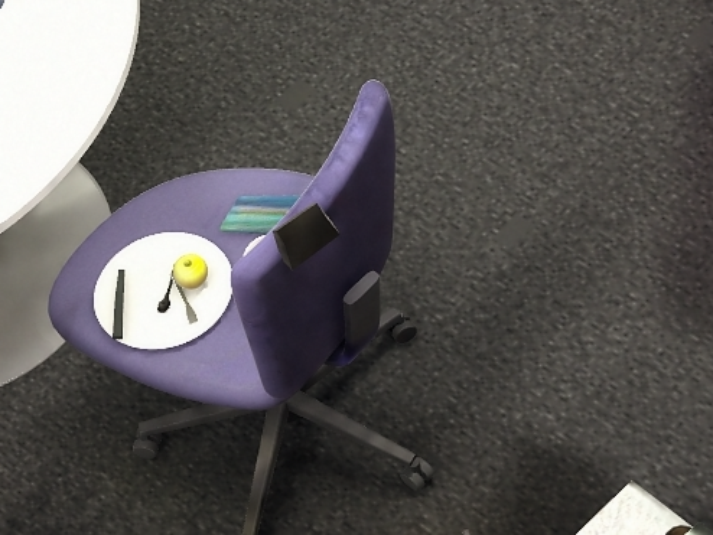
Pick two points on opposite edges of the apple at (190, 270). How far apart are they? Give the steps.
Actual size: about 6.4 cm
Opposite edges: (190, 254), (190, 289)
Size in the image = 289 - 254 = 35 px
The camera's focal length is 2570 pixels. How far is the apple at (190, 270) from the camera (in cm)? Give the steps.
Distance from the camera = focal length * actual size / size in the image = 2570 * 6.4 / 35 = 469.9 cm
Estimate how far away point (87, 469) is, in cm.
518.5
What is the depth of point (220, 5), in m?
5.882
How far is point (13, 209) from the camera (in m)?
4.665
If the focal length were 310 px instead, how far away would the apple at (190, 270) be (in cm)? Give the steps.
Distance from the camera = focal length * actual size / size in the image = 310 * 6.4 / 35 = 56.7 cm
